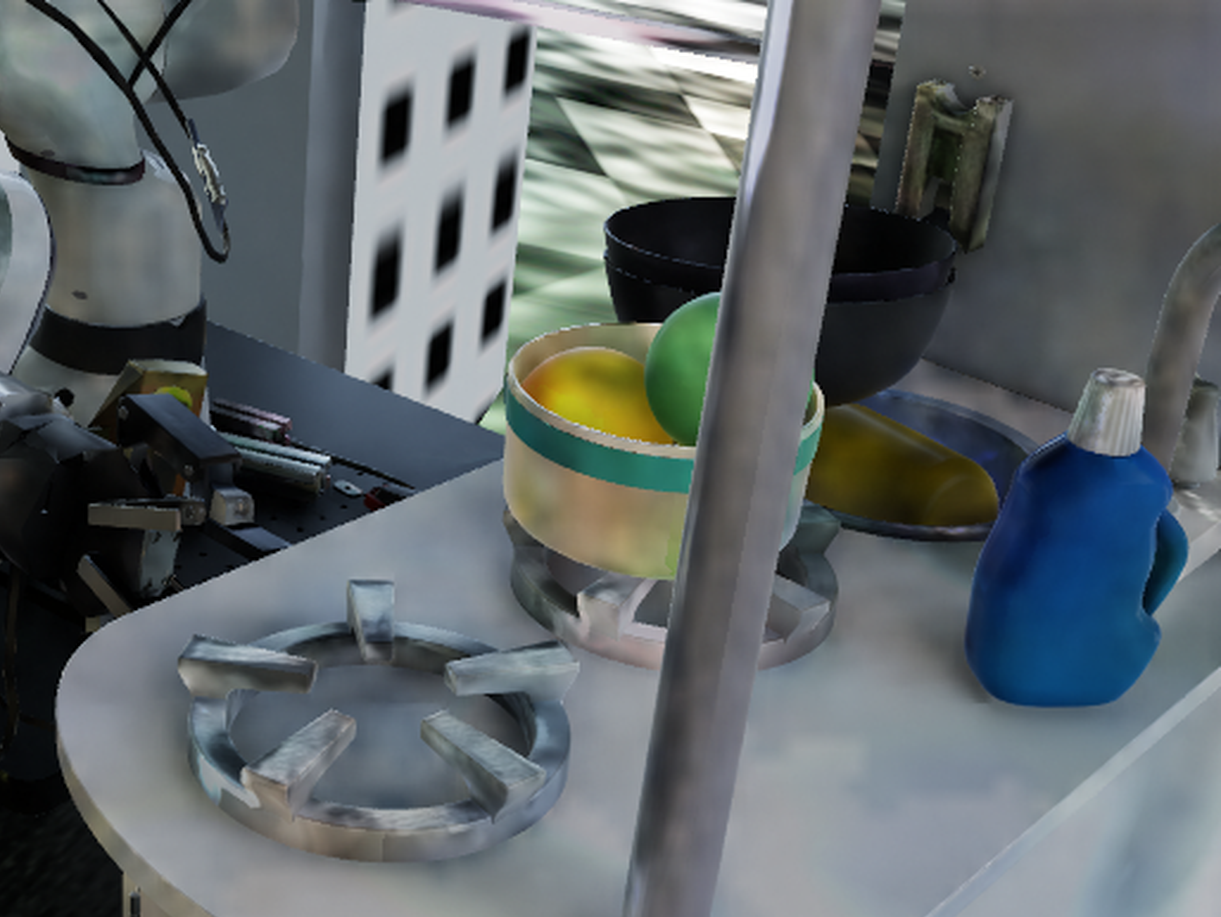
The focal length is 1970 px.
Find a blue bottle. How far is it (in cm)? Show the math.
Position in the image: (1065, 630)
Edges: (1031, 707), (1118, 456)
Size in the image = √((1118 - 1031)² + (707 - 456)²) = 266 px
Physical size ≈ 10.1 cm
Distance from the camera = focal length · physical size / size in the image = 1970 · 10.1 / 266 = 74.8 cm
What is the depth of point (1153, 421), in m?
0.828
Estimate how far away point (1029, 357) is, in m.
1.004
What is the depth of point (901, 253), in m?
1.001
